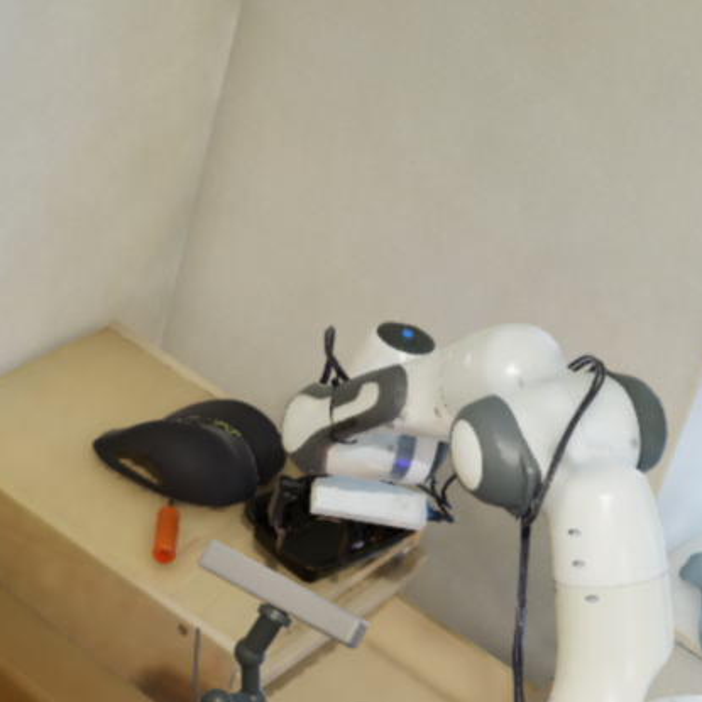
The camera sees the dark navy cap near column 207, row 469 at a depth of 3.57 meters.
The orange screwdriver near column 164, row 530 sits 3.52 meters from the camera.
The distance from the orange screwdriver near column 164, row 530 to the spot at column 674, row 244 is 0.71 meters.
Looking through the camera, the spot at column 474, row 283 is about 3.63 meters away.
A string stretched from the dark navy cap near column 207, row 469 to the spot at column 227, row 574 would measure 0.83 meters.
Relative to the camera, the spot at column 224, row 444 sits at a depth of 3.60 meters.
